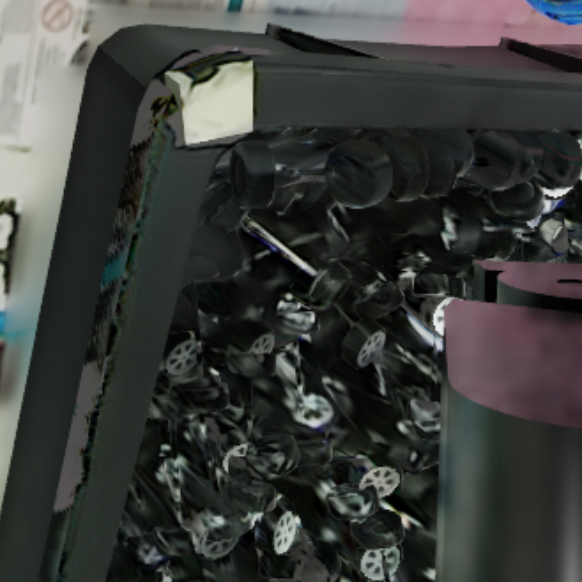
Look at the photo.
(1) What is the distance between the camera and the black wheel axle bin near (x=131, y=199)? I need it in centimeters. A rough figure will do. Leave out the unit.
Solution: 22
(2) At what distance from the camera does point (x=476, y=91) appear? I need it in centimeters. A rough figure will do. Leave out the unit.
Solution: 26
(3) Relative to the camera, is point (x=457, y=46) nearer than point (x=84, y=535)? Answer yes or no.
Solution: no
(4) How far is it from point (x=476, y=91) over to the black wheel axle bin near (x=131, y=199)? I need it in centimeters. A rough figure will do. Leave out the unit.
Solution: 11
(5) Is point (x=163, y=168) less than 10 centimetres away from where the picture was taken? Answer yes or no.
Solution: no
(6) At what distance from the camera does point (x=315, y=467) appear? I need it in centimeters. A rough figure will do. Leave out the unit.
Solution: 38
(7) does point (x=241, y=298) exceed 44 centimetres in distance from the camera
Answer yes or no.
Solution: no
